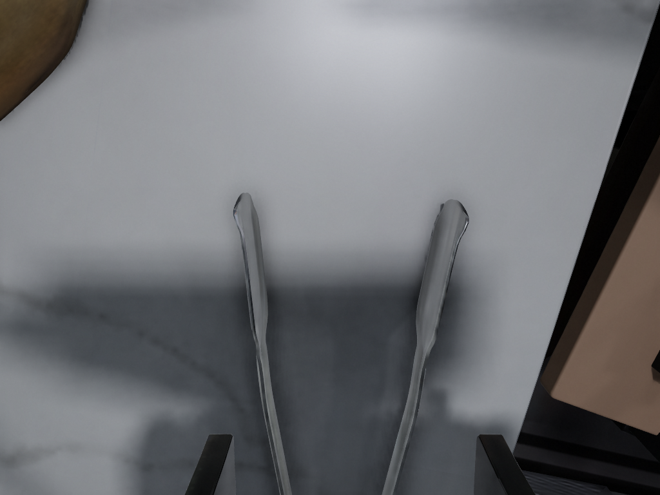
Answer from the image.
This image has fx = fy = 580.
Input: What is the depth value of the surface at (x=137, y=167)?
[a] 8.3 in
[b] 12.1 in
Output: a
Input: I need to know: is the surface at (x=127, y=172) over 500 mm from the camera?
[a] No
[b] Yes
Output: a
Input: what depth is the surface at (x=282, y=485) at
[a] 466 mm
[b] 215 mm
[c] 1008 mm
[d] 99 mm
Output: b
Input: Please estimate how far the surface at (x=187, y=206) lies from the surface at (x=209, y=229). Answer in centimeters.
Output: 1.2 cm
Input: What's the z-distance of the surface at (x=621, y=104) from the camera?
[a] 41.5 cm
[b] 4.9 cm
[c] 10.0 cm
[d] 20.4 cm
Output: d
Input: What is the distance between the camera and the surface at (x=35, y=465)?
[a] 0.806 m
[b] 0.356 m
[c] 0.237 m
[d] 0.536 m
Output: c
